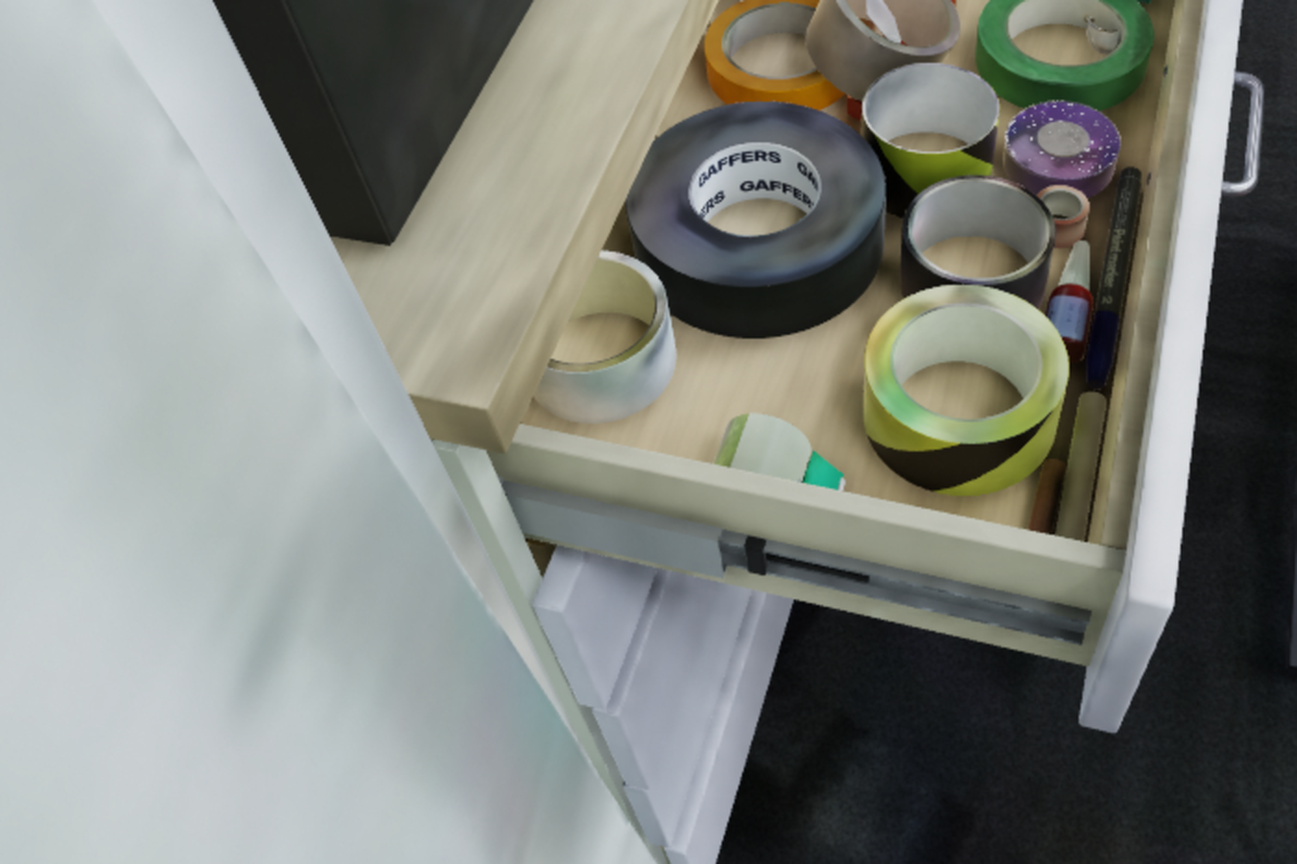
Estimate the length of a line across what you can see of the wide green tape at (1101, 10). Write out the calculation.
Physical size ≈ 11.6 cm
Edges: (977, 40), (1152, 45)
Size in pixels = sqrt((1152 - 977)^2 + (45 - 40)^2) = 175 px
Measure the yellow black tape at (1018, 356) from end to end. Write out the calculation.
Physical size ≈ 11.8 cm
Edges: (966, 285), (966, 495)
Size in pixels = 495 - 285 = 210 px
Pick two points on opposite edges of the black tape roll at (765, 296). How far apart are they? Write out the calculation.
Physical size ≈ 15.2 cm
Edges: (627, 220), (883, 220)
Size in pixels = 883 - 627 = 256 px
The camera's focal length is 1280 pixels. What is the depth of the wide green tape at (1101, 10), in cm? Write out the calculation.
Depth = focal length * physical size / size in pixels = 1280 * 11.6 / 175 = 84.8 cm
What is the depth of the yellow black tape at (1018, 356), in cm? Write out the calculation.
Depth = focal length * physical size / size in pixels = 1280 * 11.8 / 210 = 71.9 cm
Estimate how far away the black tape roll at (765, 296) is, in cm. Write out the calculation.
Depth = focal length * physical size / size in pixels = 1280 * 15.2 / 256 = 76.0 cm
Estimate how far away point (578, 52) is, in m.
0.69
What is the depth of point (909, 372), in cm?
73.3
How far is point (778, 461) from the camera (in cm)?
64.6
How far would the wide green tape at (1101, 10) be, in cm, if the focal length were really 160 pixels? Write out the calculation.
Depth = focal length * physical size / size in pixels = 160 * 11.6 / 175 = 10.6 cm
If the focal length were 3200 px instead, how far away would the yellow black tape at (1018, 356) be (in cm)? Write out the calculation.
Depth = focal length * physical size / size in pixels = 3200 * 11.8 / 210 = 179.8 cm
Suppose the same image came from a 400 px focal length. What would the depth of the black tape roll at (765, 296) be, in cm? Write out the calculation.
Depth = focal length * physical size / size in pixels = 400 * 15.2 / 256 = 23.8 cm
